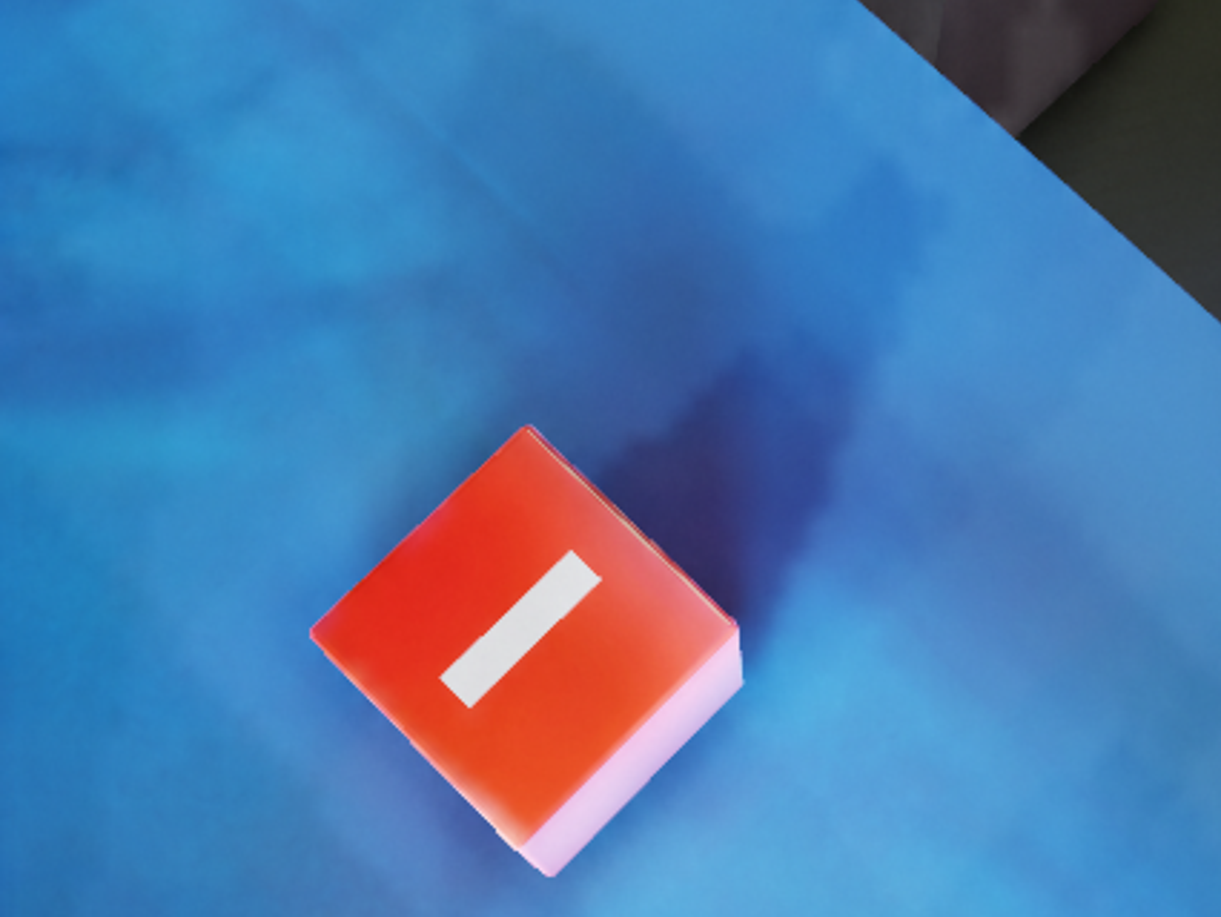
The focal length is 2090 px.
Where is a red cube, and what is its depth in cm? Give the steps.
Location: (591, 620)
Opposite edges: (427, 756), (647, 536)
Apparent size = √((647 - 427)² + (756 - 536)²) = 311 px
Physical size ≈ 3.0 cm
Depth = focal length · physical size / apparent size = 2090 · 3.0 / 311 = 20.2 cm
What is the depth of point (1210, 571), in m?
0.23
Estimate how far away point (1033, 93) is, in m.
0.79
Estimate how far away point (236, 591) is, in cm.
23.4
